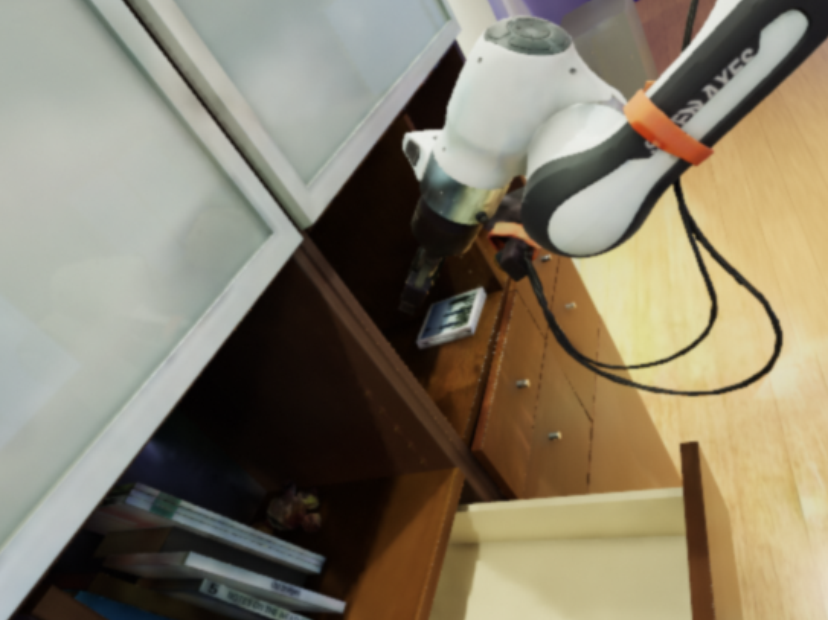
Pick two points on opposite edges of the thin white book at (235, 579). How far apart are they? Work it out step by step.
Real size ~ 23.8 cm
Endpoints: (124, 554), (344, 605)
Apparent size = sqrt((344 - 124)**2 + (605 - 554)**2) = 226 px
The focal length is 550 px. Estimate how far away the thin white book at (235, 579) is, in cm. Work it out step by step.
Depth = focal length * real size / apparent size = 550 * 23.8 / 226 = 57.9 cm
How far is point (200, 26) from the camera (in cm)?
49.0
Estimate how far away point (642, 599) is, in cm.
56.7
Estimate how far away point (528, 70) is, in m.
0.442
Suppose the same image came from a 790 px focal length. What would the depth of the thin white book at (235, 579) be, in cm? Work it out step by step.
Depth = focal length * real size / apparent size = 790 * 23.8 / 226 = 83.2 cm
